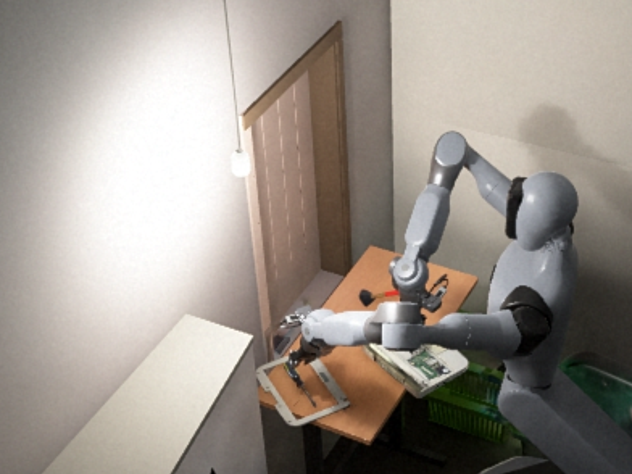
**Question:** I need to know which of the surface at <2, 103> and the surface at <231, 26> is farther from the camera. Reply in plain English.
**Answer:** The more distant is the surface at <231, 26>.

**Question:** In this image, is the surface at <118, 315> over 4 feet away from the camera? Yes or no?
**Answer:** Yes

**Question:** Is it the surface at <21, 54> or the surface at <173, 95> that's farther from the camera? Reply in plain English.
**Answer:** The surface at <173, 95> is further.

